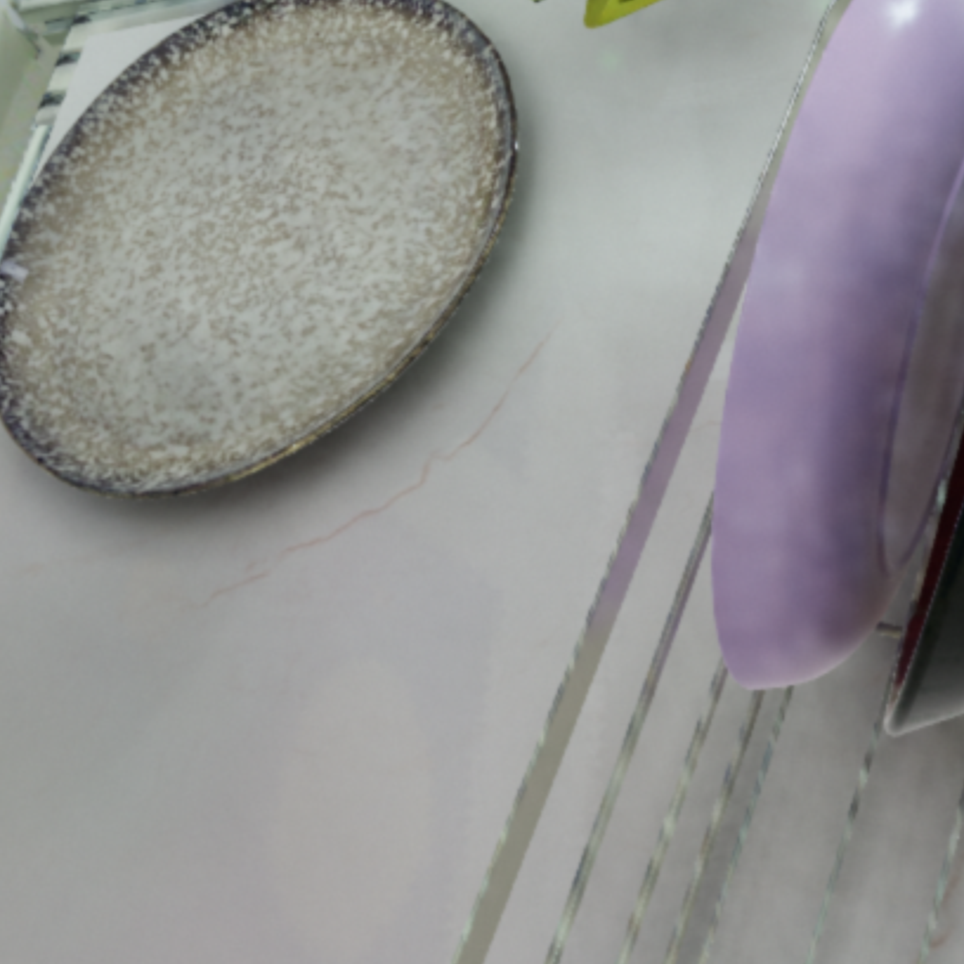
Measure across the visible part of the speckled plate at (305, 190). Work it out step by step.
Real span ≈ 27.8 cm
Opposite edges: (28, 456), (467, 16)
Apparent span = √((467 - 28)² + (456 - 16)²) = 622 px
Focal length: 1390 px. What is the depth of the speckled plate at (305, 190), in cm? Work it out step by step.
Depth = focal length × real span / apparent span = 1390 × 27.8 / 622 = 62.1 cm
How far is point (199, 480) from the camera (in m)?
0.561
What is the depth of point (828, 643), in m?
0.350
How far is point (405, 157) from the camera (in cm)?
62.9
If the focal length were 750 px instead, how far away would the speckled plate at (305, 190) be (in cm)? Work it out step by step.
Depth = focal length × real span / apparent span = 750 × 27.8 / 622 = 33.5 cm
